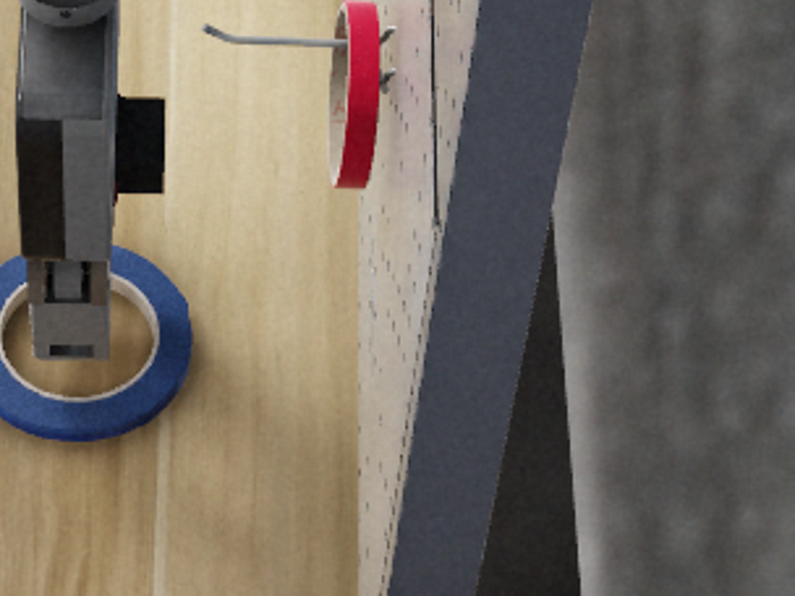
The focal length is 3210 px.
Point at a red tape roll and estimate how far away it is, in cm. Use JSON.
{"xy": [359, 66], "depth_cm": 143.8}
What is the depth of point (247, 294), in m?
1.652
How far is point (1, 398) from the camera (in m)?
1.597
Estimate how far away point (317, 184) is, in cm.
169.6
